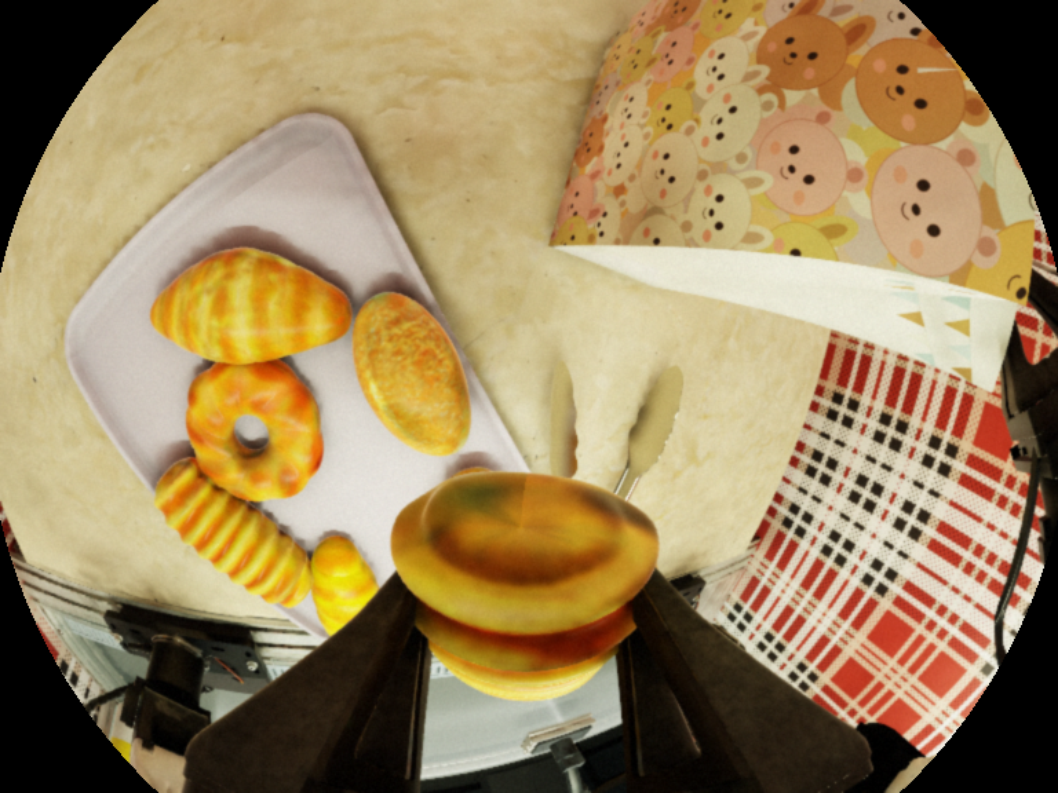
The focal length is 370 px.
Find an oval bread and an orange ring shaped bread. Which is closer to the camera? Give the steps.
Oval bread: pixel (427, 393), depth ≈ 20.5 cm
Orange ring shaped bread: pixel (214, 401), depth ≈ 17.6 cm
Compare the depths: 17.6 < 20.5
Answer: orange ring shaped bread
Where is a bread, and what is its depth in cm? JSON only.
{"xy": [522, 631], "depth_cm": 5.9}
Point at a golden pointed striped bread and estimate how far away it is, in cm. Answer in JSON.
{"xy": [245, 307], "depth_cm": 15.5}
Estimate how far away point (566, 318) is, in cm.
28.0
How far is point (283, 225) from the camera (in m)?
0.179
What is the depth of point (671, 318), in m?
0.320
